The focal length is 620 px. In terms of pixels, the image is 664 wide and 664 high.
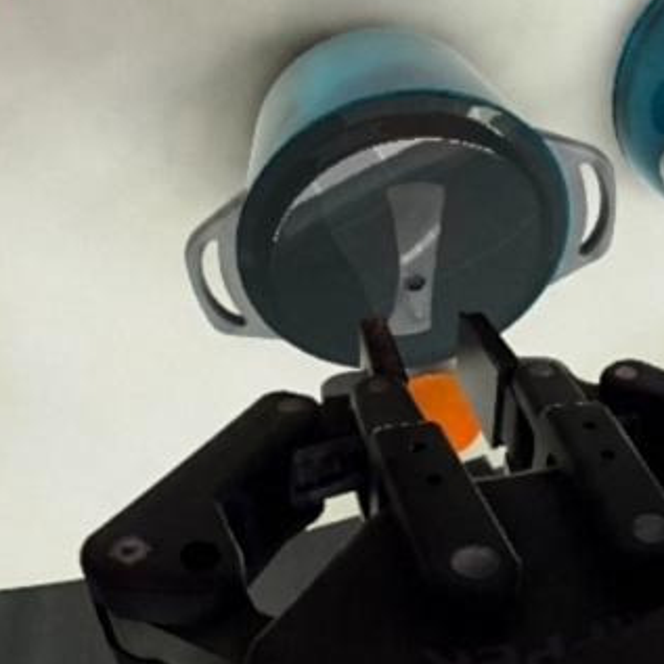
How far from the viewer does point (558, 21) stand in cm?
22.9

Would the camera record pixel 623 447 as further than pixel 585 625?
Yes

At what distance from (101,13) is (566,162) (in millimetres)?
186

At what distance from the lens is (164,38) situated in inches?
8.81

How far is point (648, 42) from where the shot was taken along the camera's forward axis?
0.720 ft

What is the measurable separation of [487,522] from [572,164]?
144 millimetres

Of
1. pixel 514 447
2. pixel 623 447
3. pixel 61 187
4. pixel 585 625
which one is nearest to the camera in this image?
pixel 585 625

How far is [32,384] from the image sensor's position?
357 millimetres

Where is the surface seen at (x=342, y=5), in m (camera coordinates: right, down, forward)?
(0.006, -0.127, 0.221)

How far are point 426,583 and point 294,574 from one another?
109.8 cm

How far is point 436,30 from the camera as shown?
23.0 centimetres

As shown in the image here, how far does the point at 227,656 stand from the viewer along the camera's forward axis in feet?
0.248

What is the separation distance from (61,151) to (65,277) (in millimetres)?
74

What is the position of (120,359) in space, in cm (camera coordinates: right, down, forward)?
(-12.1, 1.8, 34.5)

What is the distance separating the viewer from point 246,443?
110 mm

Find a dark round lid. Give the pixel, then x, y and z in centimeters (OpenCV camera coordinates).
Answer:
(332,212), at (0.0, -3.6, 18.4)

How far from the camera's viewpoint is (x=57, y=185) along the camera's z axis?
0.266 meters

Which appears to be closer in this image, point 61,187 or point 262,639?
point 262,639
